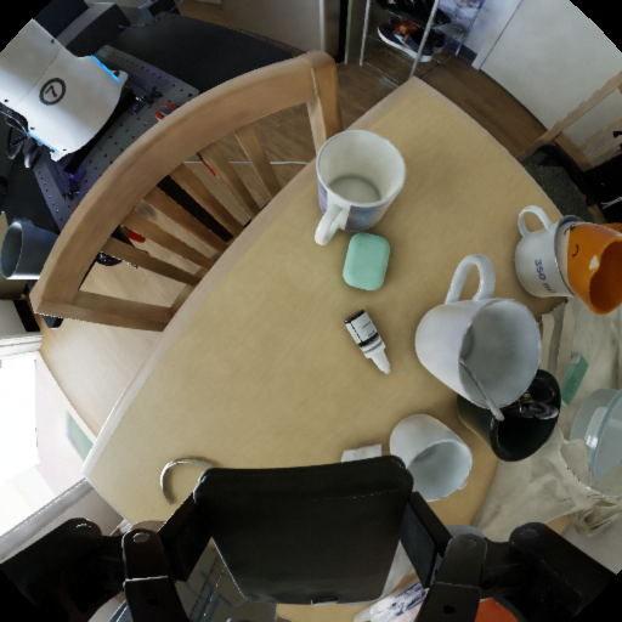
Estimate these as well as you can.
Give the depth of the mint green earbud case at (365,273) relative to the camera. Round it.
11 in
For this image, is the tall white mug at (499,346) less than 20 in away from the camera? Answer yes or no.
yes
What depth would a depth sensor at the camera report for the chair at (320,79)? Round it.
9 in
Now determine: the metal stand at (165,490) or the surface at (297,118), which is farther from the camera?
the surface at (297,118)
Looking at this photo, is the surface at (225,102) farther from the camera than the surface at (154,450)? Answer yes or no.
no
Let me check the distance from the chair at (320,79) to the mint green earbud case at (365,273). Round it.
9 in
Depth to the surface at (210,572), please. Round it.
10 in
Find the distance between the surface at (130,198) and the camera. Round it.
10 in
